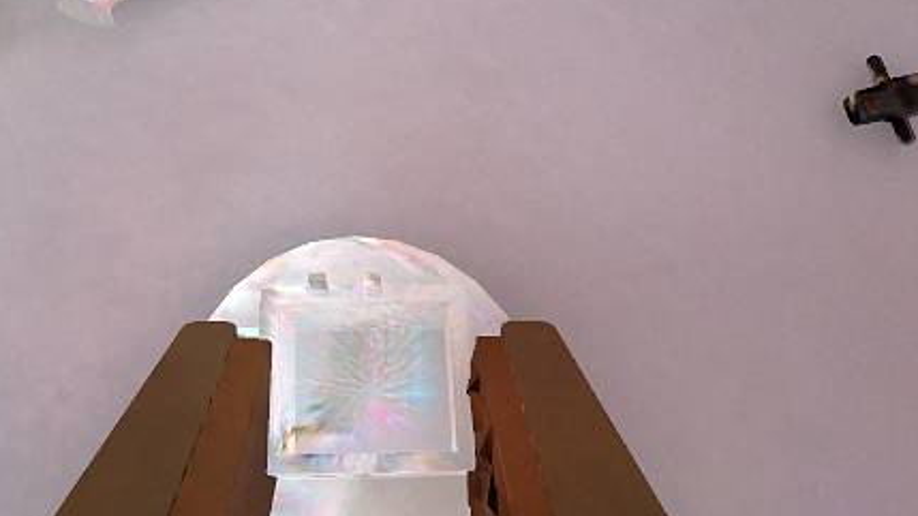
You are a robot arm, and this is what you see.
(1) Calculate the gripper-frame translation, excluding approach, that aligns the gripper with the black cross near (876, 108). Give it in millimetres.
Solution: Move 61 mm right and 16 mm up.
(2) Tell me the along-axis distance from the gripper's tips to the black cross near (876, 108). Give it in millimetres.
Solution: About 39 mm, forward only.
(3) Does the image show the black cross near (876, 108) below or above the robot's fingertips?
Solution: In the image, the black cross near (876, 108) is above the robot's fingertips.
